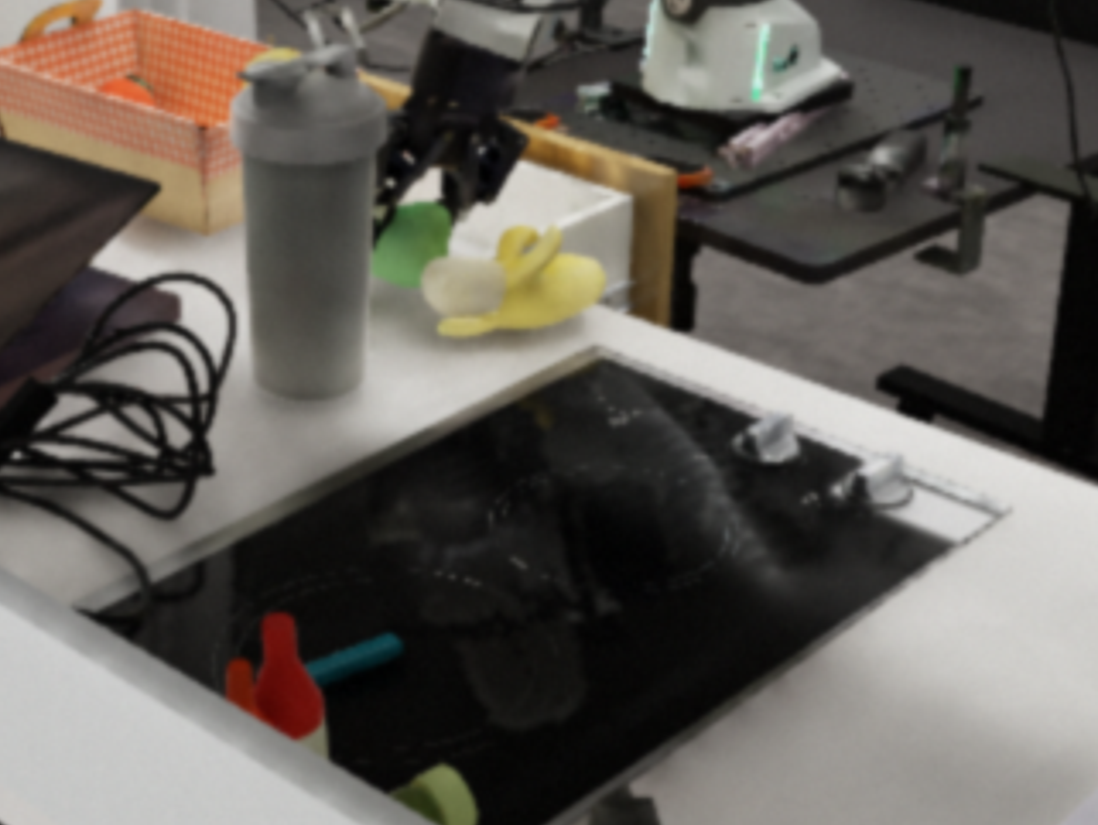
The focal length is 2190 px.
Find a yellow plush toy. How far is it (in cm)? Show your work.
Pixel: (470, 289)
Edge pixels: (441, 312), (579, 256)
Span in the image = √((579 − 441)² + (312 − 256)²) = 149 px
Actual span ≈ 10.5 cm
Distance = focal length × actual span ÷ span in the image = 2190 × 10.5 ÷ 149 = 154.3 cm
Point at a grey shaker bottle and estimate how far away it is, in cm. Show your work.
Pixel: (306, 285)
Edge pixels: (246, 275), (368, 275)
Span in the image = 368 − 246 = 122 px
Actual span ≈ 7.8 cm
Distance = focal length × actual span ÷ span in the image = 2190 × 7.8 ÷ 122 = 140.0 cm
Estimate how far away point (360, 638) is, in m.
1.144
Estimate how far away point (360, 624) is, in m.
1.157
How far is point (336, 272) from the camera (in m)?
1.374
